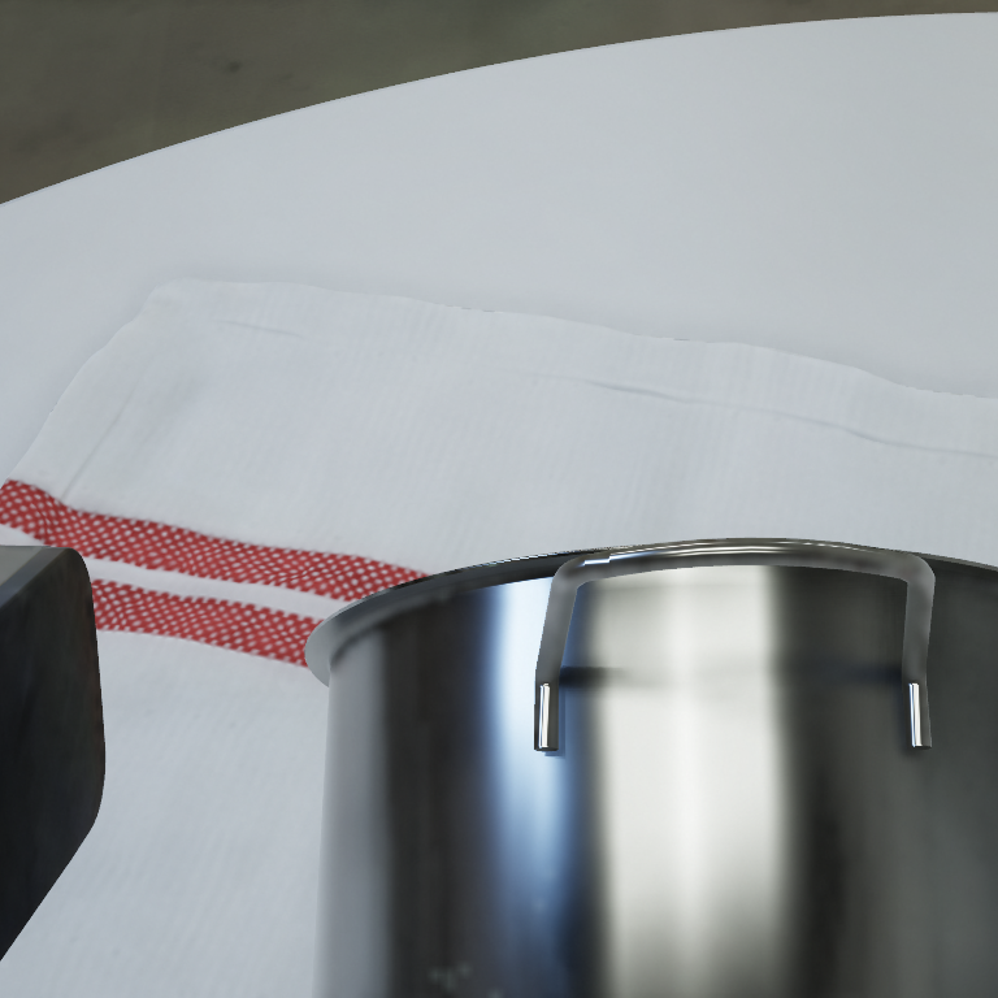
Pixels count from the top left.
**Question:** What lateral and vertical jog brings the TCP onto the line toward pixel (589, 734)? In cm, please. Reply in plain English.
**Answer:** Needs 0.2 cm right and 1.6 cm down to point at pixel (589, 734).

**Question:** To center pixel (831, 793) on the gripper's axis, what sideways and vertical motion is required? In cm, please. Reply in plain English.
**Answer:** The move is 2.4 cm right and 2.0 cm down.

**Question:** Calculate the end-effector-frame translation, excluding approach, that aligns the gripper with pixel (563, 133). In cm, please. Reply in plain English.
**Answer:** 0.1 cm left and 3.5 cm up to line up with pixel (563, 133).

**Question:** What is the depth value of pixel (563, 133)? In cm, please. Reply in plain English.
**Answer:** It's 34.9 cm away.

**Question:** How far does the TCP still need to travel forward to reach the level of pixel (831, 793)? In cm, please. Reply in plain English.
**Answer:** Close to 1.1 cm.

